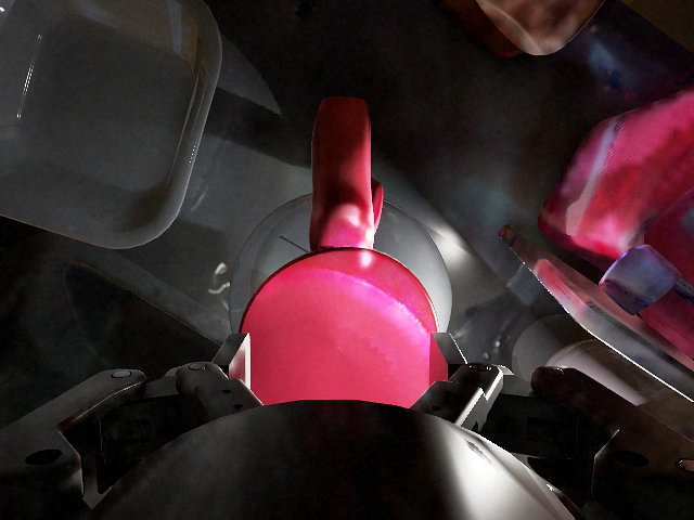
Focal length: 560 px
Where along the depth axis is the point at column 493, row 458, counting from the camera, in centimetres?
About 6.3 cm from the camera.
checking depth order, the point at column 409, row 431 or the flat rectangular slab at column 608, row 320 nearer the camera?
the point at column 409, row 431
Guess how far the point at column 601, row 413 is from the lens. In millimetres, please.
Its depth is about 119 mm.
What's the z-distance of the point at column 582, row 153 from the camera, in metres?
The depth is 0.305 m.
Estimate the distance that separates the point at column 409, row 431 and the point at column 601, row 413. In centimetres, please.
Looks like 7.7 cm.
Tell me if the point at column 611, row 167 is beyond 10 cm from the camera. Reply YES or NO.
YES
